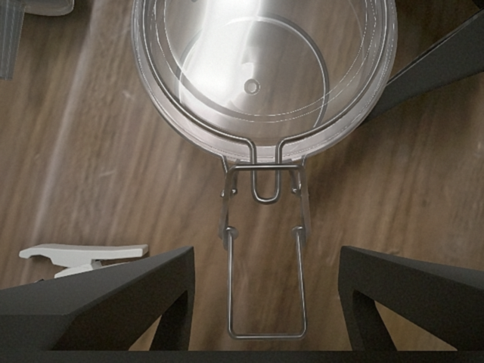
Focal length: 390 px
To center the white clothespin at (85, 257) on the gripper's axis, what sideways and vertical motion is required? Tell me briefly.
The gripper should go 3.2 inches left and 1.2 inches down.
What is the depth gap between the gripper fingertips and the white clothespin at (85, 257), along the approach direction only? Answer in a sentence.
The along-axis distance from the fingertips to the white clothespin at (85, 257) works out to 2.4 inches.
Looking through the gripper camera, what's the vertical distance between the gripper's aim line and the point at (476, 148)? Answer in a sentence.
On the wrist cam picture, the point at (476, 148) is away from where the fingers aim, vertically, by 0.6 inches up.
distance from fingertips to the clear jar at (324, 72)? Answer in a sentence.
Distance from the claw tips to the clear jar at (324, 72) is estimated at 2.3 inches.
